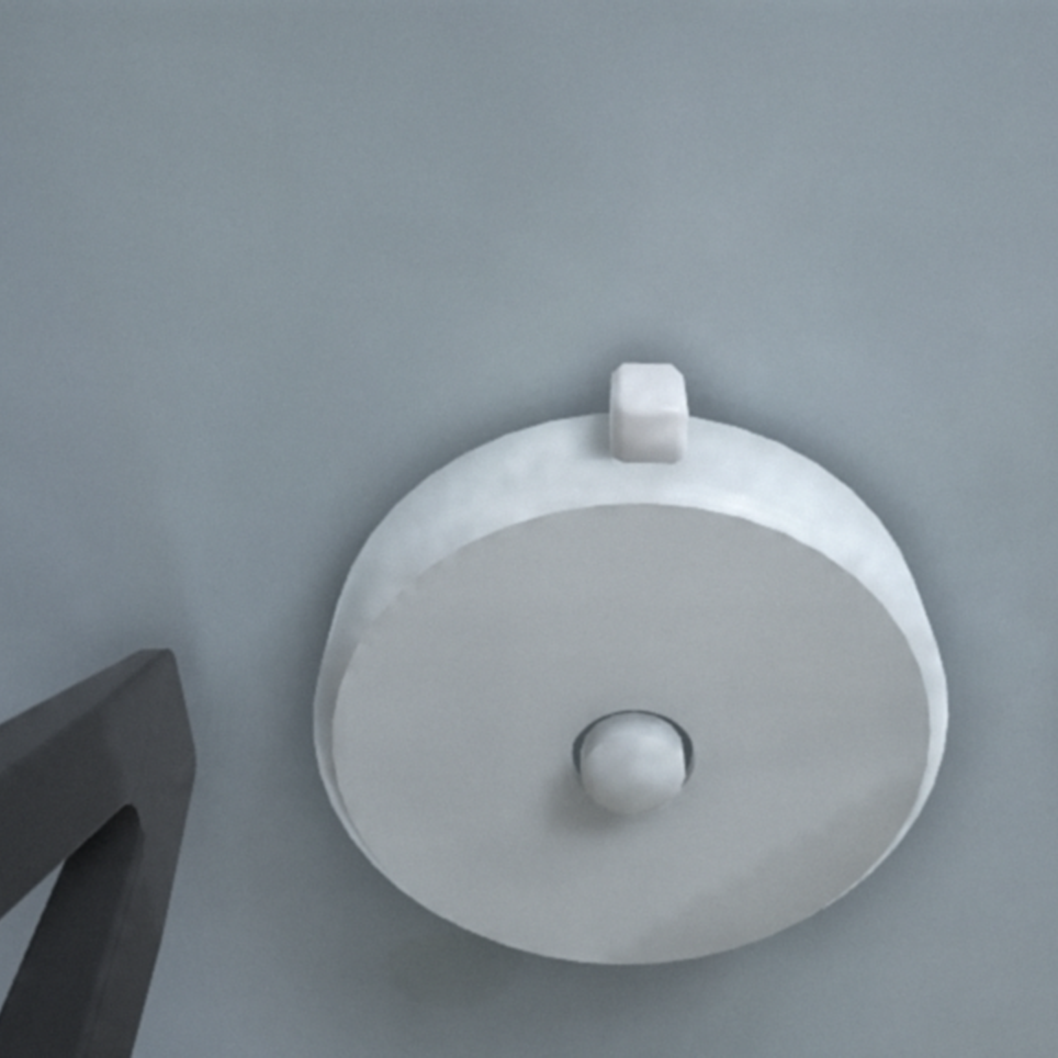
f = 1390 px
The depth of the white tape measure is 11.2 cm.
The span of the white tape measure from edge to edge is 5.6 cm.
